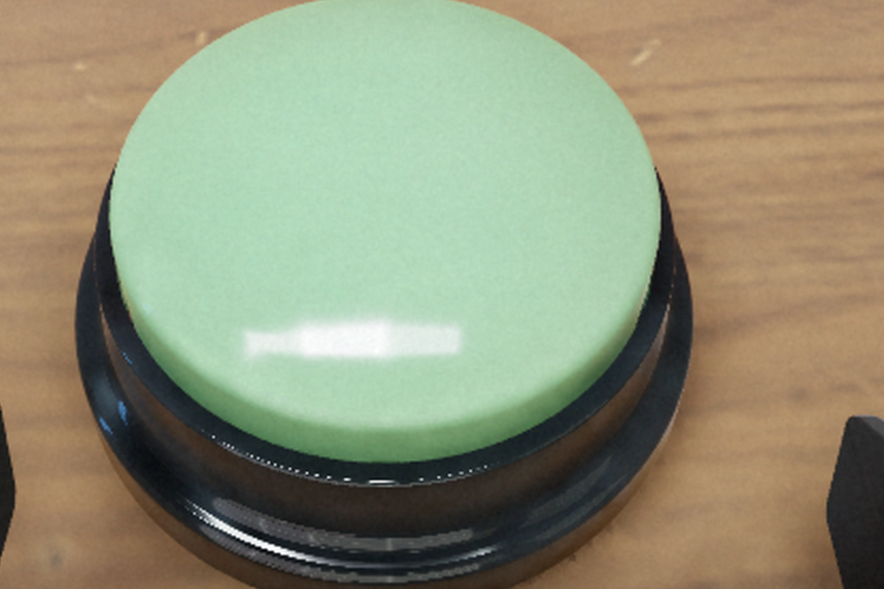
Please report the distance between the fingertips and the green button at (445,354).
1.1 centimeters
